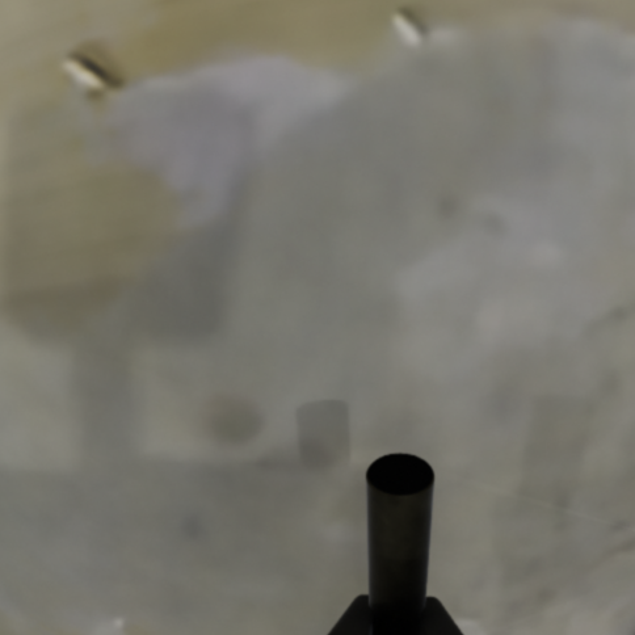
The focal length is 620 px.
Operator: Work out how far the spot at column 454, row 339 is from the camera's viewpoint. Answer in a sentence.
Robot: It's 115 mm away.
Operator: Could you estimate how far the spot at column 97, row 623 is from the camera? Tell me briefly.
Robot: Around 168 mm.
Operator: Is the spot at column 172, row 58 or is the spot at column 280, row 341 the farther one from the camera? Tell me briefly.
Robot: The spot at column 280, row 341, I'd say.
